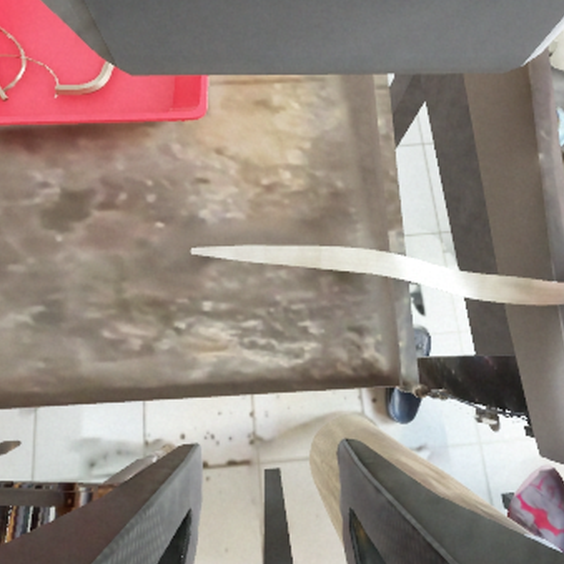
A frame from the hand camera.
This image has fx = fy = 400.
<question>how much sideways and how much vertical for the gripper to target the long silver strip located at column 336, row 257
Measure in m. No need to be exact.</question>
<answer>right: 0.06 meters; up: 0.01 meters</answer>
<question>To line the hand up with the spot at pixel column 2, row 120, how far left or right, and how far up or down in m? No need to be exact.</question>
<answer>left: 0.24 meters; up: 0.12 meters</answer>
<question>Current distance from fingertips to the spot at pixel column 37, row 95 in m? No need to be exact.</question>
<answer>0.45 meters</answer>
